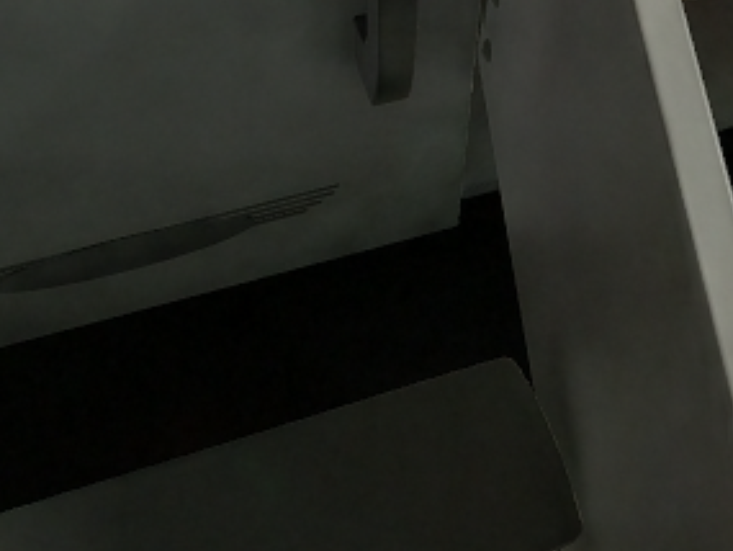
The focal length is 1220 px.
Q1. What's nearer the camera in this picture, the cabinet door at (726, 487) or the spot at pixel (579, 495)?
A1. the cabinet door at (726, 487)

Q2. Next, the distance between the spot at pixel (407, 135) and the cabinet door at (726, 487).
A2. 261 mm

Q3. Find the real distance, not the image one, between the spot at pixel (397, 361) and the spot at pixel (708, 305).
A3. 351 mm

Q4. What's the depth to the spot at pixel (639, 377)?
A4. 232 mm

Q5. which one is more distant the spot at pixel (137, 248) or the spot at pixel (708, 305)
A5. the spot at pixel (137, 248)

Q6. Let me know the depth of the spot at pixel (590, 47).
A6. 242 mm

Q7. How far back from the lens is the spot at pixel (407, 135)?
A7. 429 mm

